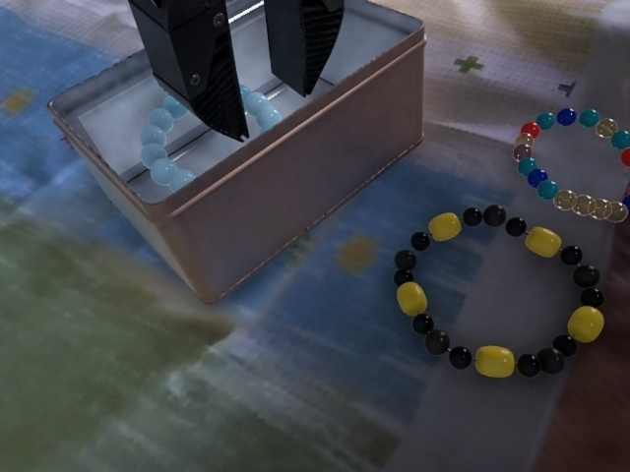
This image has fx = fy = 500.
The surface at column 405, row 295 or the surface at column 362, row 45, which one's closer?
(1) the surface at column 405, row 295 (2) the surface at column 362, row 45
1
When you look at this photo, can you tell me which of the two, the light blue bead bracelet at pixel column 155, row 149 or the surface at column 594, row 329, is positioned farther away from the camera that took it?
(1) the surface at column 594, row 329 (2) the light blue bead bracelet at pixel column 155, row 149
2
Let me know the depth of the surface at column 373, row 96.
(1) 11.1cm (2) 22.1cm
2
